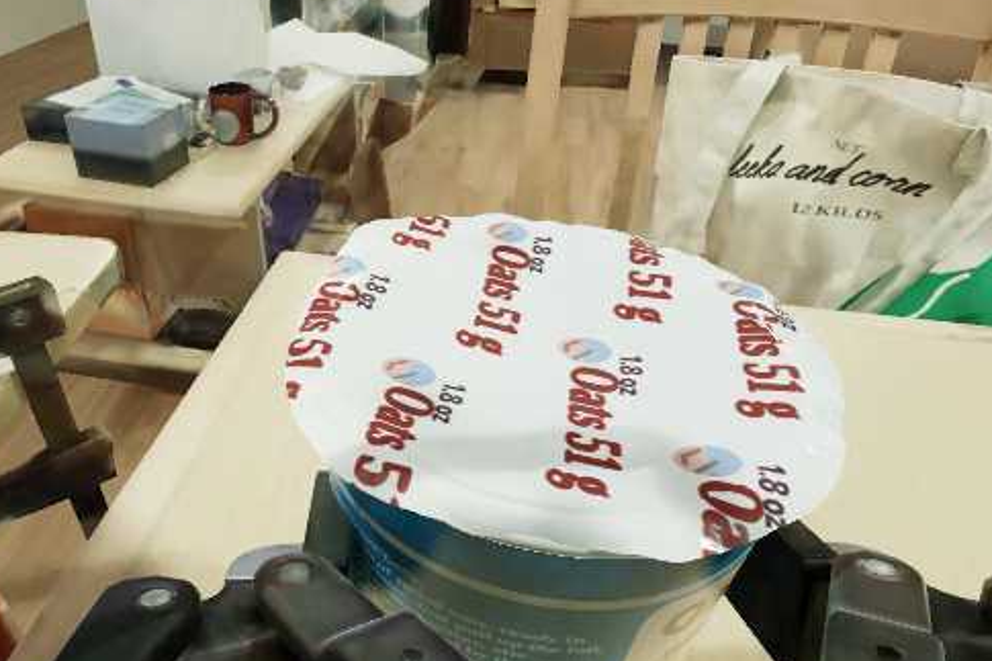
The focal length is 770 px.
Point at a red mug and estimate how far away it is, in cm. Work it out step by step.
Location: (230, 121)
Endpoints: (212, 117), (278, 108)
Size in pixels = sqrt((278 - 212)^2 + (117 - 108)^2) = 67 px
Actual size: about 12.3 cm
Depth = focal length * actual size / size in pixels = 770 * 12.3 / 67 = 141.4 cm
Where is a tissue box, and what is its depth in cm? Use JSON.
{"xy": [127, 134], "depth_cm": 124.0}
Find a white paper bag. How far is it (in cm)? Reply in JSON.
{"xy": [181, 29], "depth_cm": 163.5}
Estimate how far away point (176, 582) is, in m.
0.108
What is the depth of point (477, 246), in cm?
16.7
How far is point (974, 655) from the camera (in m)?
0.107
